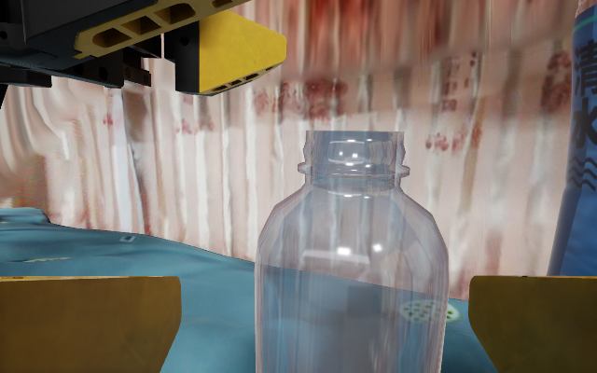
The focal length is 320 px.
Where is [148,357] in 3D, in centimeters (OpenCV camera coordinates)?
(-3.5, 4.0, 7.4)

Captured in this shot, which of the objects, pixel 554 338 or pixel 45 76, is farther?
pixel 45 76

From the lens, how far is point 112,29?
10.7 centimetres

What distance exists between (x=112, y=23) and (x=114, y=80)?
70mm

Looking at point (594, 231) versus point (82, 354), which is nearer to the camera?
point (82, 354)

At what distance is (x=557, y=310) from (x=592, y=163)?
4.08 inches

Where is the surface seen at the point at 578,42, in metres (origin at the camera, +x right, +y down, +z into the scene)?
(0.118, -0.061, 0.135)

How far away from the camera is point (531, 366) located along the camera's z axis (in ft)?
0.223

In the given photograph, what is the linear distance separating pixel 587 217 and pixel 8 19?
22.2 cm

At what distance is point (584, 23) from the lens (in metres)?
0.130

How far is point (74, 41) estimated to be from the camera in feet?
0.318

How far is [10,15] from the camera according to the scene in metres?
0.100

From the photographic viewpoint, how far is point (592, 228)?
5.09 inches

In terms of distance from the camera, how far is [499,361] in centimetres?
7.8

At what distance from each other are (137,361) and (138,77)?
17.3 centimetres

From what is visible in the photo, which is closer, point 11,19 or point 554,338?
point 554,338

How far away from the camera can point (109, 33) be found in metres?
0.107
